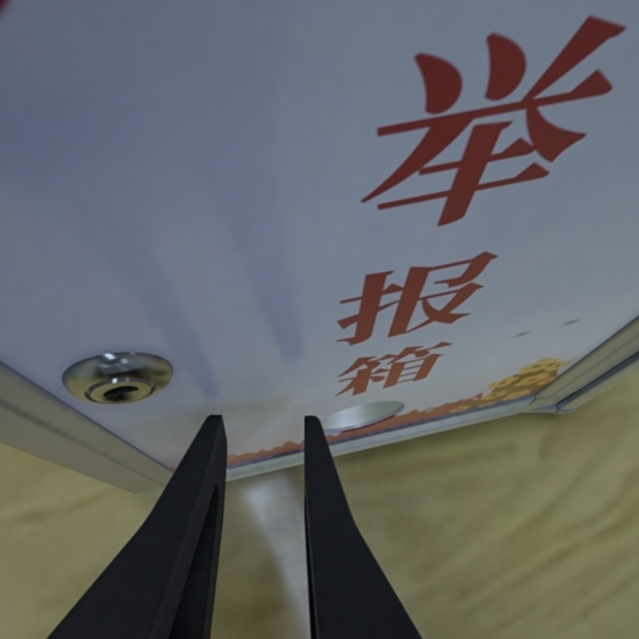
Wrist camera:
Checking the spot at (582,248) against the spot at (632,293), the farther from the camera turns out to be the spot at (632,293).
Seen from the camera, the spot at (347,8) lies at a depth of 0.040 m.
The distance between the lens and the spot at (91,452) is 0.123 m.
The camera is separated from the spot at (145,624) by 0.070 m.
